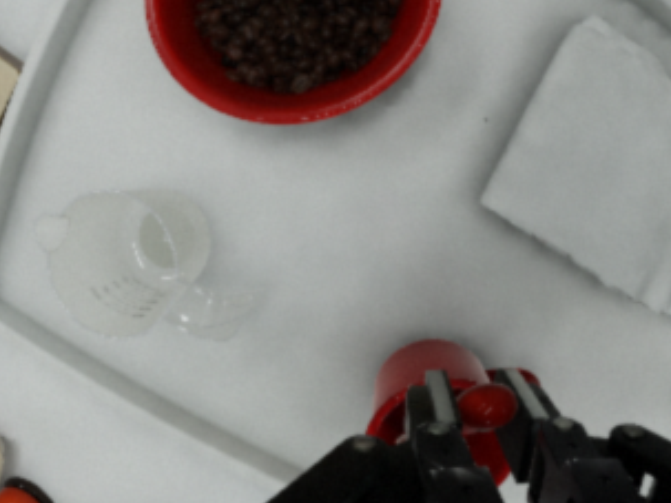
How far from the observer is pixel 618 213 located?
0.289m

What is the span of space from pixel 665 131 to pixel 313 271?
24.9cm

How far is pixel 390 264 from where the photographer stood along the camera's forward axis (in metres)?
0.330

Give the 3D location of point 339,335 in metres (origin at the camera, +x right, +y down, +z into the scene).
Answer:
(0.003, 0.057, 0.342)

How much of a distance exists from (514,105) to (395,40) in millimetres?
91

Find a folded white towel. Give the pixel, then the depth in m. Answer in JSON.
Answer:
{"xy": [583, 185], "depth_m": 0.288}

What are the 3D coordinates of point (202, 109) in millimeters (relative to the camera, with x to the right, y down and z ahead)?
(-87, -93, 319)

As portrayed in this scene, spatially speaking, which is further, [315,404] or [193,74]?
[315,404]

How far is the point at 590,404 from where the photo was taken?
0.339m

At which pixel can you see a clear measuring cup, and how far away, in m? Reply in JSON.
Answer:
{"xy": [153, 235], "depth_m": 0.336}

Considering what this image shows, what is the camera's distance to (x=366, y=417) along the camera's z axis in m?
0.353

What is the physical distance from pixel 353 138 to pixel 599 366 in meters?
0.239

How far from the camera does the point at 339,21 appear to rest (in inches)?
10.98

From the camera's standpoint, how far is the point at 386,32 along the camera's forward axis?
0.912ft

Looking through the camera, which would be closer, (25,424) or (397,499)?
(397,499)

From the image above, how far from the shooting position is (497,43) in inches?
11.73

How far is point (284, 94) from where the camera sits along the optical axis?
0.290 meters

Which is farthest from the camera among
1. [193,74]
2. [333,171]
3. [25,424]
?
[25,424]

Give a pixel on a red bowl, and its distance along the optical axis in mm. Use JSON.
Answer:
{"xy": [195, 74], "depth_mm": 266}

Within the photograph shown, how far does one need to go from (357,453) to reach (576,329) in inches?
10.85
